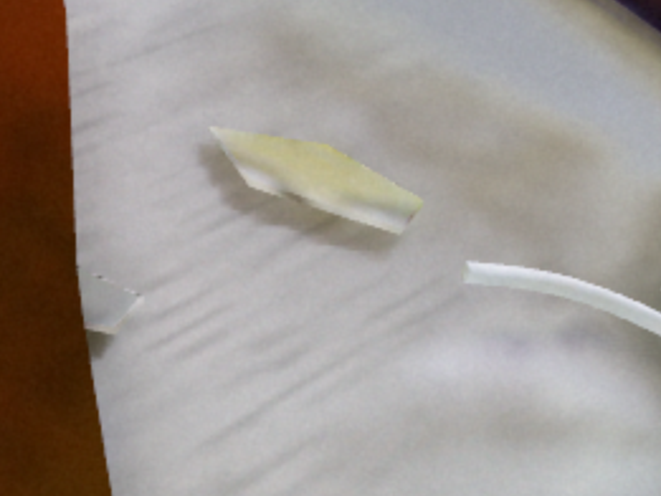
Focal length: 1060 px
sensor-to-surface at x=34, y=229 distance (cm): 11
the surface at x=39, y=99 depth (from camera) (cm): 12
viewer distance to the surface at x=330, y=163 (cm): 12
real distance the surface at x=330, y=163 to the surface at x=39, y=99 (cm): 3
